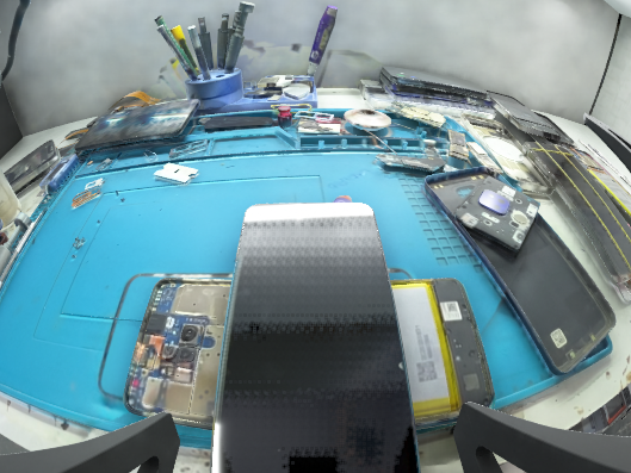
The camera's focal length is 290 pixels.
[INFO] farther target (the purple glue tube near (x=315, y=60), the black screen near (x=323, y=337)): the purple glue tube
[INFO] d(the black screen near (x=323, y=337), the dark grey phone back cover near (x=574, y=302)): 16.8 cm
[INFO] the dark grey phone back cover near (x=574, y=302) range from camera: 13.3 cm
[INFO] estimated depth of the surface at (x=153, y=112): 27.8 cm
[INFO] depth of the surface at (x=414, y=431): 8.6 cm
